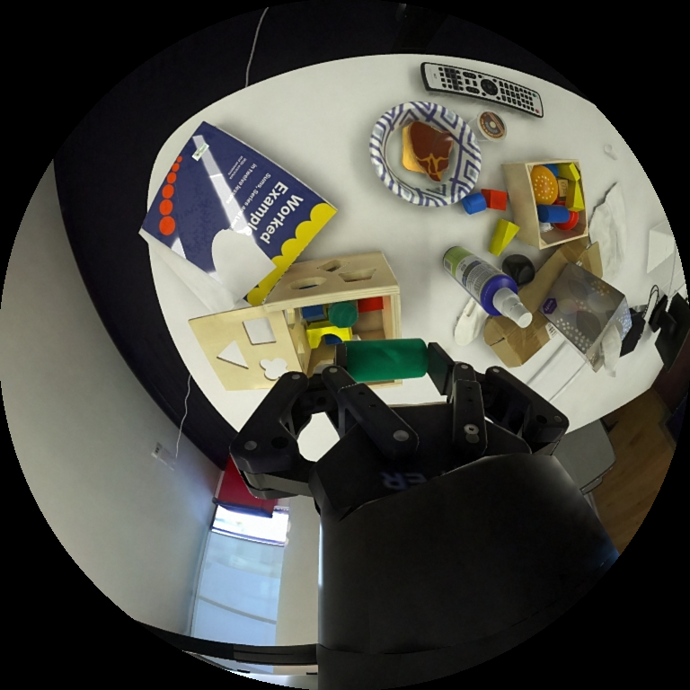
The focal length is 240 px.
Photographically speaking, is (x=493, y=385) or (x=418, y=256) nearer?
(x=493, y=385)

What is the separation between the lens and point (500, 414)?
0.112 meters

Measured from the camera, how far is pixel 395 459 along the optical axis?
66 millimetres

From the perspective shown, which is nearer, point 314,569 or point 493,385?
point 493,385

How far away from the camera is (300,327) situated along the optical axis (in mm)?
334

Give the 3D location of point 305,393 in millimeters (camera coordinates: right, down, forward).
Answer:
(-19, 23, 112)

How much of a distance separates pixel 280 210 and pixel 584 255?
50.8 centimetres

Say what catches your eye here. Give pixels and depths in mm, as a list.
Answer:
- spray bottle (482, 279): 229 mm
- patterned bowl (446, 190): 257 mm
- blue book (181, 213): 244 mm
- tissue box (592, 331): 209 mm
- green block (415, 359): 161 mm
- white paper (249, 261): 301 mm

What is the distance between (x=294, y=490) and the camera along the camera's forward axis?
70mm

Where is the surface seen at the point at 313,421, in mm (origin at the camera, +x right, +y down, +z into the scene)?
(-81, 195, 580)

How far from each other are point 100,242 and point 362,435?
6.539 ft

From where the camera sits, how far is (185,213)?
0.246 metres

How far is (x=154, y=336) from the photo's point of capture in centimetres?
134.6

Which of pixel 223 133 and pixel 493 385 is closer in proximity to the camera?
pixel 493 385

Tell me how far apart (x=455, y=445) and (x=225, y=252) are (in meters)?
0.341

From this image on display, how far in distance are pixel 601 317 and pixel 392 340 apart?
1.095ft

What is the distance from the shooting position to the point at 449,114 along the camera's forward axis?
7.01 inches

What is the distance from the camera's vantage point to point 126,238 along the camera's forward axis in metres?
0.918
